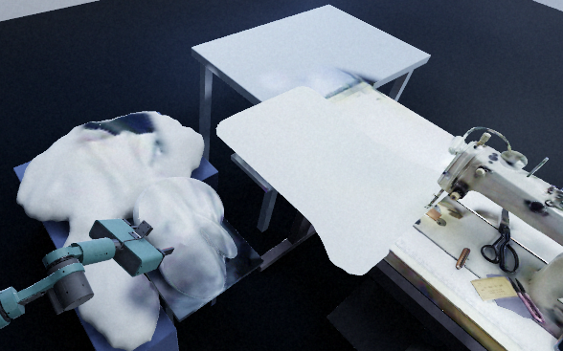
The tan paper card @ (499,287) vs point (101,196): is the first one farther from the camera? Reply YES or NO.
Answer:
NO
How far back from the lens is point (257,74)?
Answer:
140.2cm
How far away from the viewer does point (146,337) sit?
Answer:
97.2cm
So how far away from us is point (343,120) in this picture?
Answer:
121.9cm
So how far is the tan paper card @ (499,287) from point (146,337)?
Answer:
91.1cm
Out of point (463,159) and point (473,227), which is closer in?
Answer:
point (463,159)
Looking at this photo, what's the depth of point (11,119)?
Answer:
195.6cm
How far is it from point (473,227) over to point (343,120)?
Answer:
47.7cm
